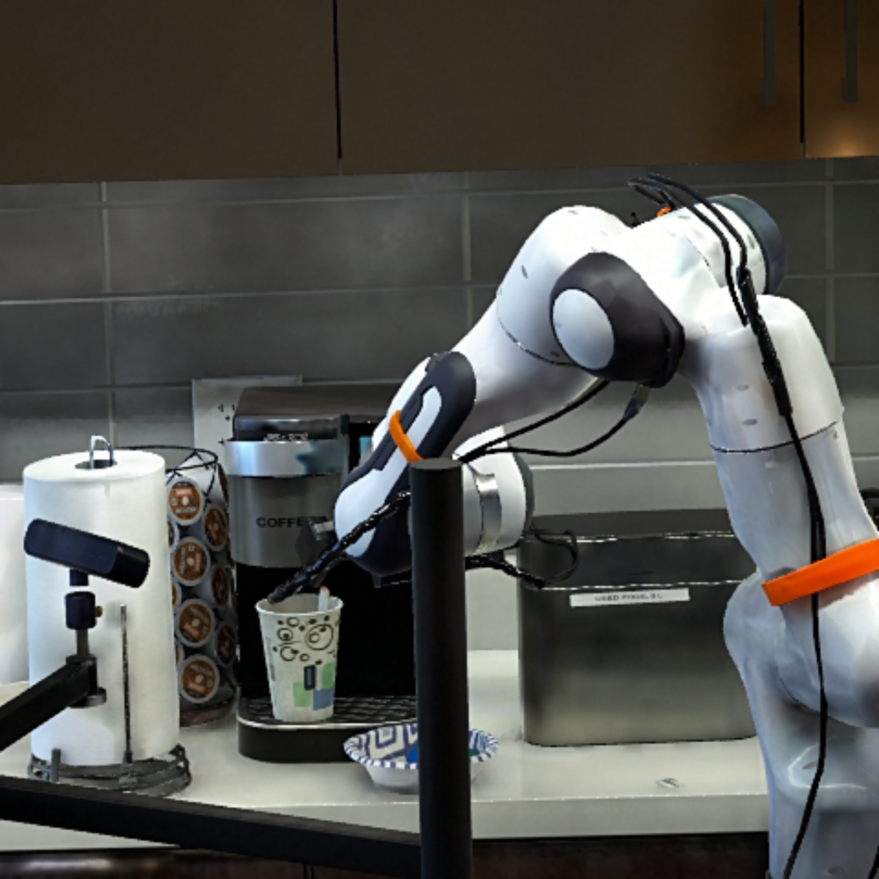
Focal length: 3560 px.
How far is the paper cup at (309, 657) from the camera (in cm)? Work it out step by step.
Actual span ≈ 7.1 cm
Endpoints: (265, 657), (336, 657)
Span in the image = 336 - 265 = 71 px
Distance = focal length · actual span / span in the image = 3560 · 7.1 / 71 = 356.0 cm
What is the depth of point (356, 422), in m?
3.646
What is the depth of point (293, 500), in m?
3.544
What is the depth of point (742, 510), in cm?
286.9
